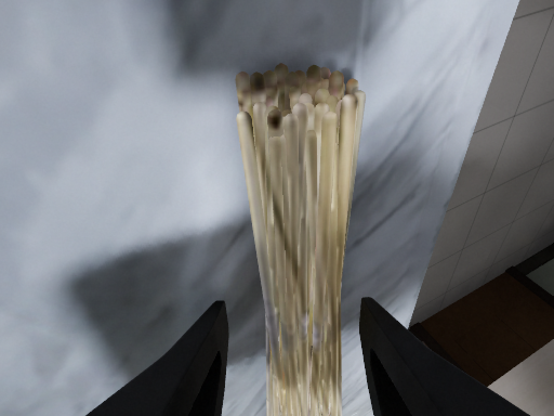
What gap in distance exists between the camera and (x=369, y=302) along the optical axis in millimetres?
107

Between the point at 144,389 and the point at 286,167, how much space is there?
4.9 cm

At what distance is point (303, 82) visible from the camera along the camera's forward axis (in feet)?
0.260

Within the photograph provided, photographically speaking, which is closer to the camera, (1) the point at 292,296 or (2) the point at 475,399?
(2) the point at 475,399

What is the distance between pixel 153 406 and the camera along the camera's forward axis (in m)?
0.064

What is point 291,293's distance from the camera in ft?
0.322

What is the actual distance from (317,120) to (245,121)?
1.3cm

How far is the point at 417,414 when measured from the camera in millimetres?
70

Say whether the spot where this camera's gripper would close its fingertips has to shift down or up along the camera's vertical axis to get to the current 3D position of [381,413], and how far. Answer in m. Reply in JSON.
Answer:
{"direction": "down", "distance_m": 0.019}

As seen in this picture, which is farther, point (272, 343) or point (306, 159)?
point (272, 343)

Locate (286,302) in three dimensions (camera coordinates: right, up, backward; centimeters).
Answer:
(0.2, -2.6, -10.0)

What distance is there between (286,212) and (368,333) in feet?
0.161

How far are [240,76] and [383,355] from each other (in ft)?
0.237

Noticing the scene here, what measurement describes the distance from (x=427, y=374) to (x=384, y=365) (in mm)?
20

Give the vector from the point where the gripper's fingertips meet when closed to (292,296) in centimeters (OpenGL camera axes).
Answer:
(-0.1, 1.0, 1.7)

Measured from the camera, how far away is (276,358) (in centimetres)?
12.6

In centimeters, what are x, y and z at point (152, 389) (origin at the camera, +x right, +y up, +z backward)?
(-2.3, -3.4, -6.9)

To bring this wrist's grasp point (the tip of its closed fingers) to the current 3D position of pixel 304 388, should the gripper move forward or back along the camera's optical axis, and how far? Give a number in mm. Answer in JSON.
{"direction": "forward", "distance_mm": 29}

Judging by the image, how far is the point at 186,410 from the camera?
0.244ft

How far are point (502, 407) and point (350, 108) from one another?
0.056 meters

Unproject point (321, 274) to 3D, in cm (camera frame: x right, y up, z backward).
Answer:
(1.1, -1.7, -9.2)

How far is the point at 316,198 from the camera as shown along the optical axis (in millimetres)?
81

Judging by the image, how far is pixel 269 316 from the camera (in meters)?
0.109

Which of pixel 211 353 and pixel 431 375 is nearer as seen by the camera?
pixel 431 375

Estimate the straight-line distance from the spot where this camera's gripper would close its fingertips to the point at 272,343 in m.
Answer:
0.013

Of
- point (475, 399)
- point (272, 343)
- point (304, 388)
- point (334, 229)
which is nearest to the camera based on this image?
point (475, 399)

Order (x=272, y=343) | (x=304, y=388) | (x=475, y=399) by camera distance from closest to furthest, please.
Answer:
(x=475, y=399) → (x=272, y=343) → (x=304, y=388)
